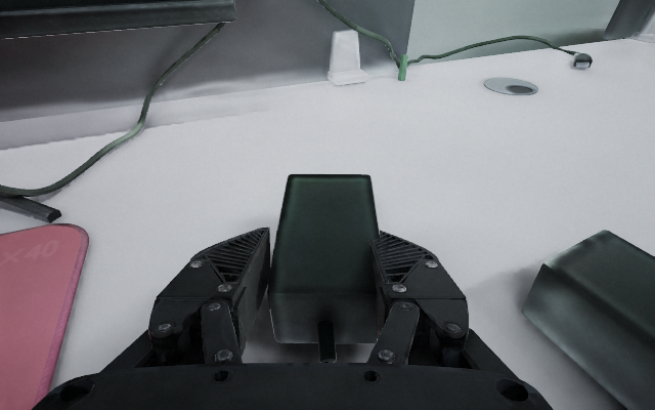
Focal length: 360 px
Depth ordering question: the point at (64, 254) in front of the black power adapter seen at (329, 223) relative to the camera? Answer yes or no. no
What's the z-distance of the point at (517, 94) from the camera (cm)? I'd say 42.4cm.
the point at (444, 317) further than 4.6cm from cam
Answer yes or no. yes
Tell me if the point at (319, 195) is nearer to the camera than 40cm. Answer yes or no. yes
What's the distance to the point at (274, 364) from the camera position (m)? Its depth is about 0.061m.
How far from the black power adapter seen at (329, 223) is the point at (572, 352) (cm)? I get 12.1cm.
